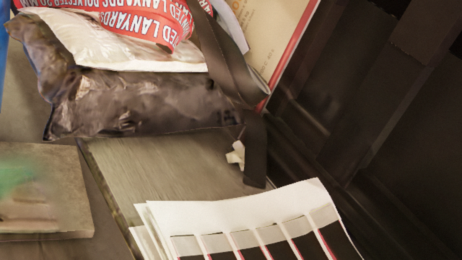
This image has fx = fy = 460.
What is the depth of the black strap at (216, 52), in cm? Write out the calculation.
Actual span ≈ 12.3 cm
Opposite edges: (194, 24), (258, 103)
Span in pixels = √((258 - 194)² + (103 - 24)²) = 102 px
Distance = focal length · actual span / span in pixels = 460 · 12.3 / 102 = 55.5 cm
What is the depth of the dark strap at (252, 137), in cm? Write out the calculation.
Actual span ≈ 9.2 cm
Opposite edges: (252, 109), (252, 180)
Span in pixels = 180 - 109 = 71 px
Distance = focal length · actual span / span in pixels = 460 · 9.2 / 71 = 59.6 cm
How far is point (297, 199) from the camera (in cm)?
48.8
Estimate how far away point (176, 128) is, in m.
0.56
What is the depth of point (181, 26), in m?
0.48
